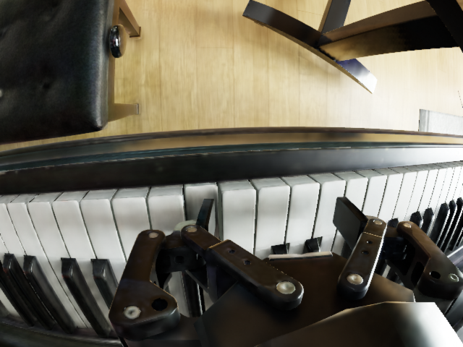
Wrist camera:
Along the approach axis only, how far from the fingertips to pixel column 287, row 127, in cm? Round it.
7 cm.
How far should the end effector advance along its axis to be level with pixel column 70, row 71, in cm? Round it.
About 19 cm along the axis.
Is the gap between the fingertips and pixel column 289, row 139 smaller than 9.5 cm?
Yes.
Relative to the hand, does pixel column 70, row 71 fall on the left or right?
I'd say left.
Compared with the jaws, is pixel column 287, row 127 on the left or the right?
I'm going with right.
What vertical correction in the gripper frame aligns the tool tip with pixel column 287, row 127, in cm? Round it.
You'd move 5 cm up.
